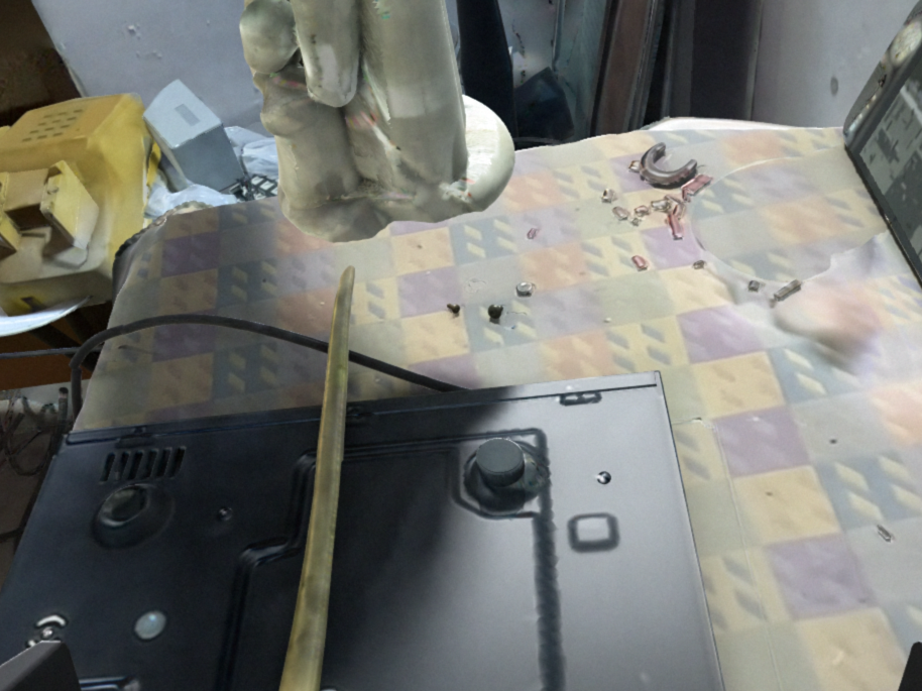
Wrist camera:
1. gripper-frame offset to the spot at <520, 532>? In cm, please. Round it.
right by 1 cm, down by 8 cm, forward by 13 cm
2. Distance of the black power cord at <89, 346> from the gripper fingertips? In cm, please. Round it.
approximately 33 cm
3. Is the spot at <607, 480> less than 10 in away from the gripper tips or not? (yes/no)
yes
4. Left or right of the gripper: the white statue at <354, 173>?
left
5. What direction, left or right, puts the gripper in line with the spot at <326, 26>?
left
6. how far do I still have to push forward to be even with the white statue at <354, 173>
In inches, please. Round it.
approximately 8 in
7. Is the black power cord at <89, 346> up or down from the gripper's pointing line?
down
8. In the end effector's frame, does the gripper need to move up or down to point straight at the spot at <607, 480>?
down
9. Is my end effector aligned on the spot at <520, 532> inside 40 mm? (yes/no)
no
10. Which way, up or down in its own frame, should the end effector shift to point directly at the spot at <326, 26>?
up
